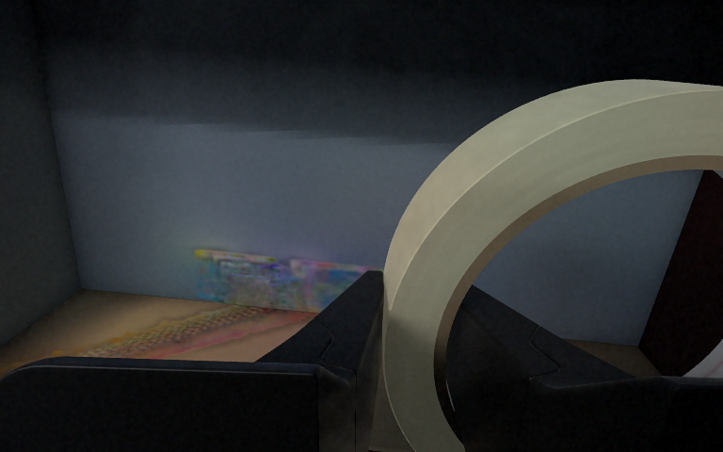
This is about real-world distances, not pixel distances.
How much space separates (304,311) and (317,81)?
0.152 m

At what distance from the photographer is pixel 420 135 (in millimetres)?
247

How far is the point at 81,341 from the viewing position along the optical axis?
249 mm

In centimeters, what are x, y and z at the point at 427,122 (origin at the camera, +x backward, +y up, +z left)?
(-24.4, 5.9, -3.8)

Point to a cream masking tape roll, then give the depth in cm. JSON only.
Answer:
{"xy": [611, 147], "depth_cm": 6.9}

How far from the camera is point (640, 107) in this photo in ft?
0.219

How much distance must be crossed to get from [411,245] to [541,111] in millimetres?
35

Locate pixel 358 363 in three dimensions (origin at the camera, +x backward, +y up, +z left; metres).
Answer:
(-0.060, -0.019, 0.000)

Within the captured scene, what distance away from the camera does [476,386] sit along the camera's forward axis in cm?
7.6

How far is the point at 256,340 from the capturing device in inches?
10.34

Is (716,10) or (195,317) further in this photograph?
(195,317)

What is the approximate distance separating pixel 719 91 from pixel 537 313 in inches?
9.43

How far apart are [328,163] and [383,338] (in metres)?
0.183

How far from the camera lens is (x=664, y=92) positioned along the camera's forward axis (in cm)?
6.6

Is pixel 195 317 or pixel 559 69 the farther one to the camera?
pixel 195 317

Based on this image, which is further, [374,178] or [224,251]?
[224,251]

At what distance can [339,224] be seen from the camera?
270mm

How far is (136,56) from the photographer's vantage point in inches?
9.53
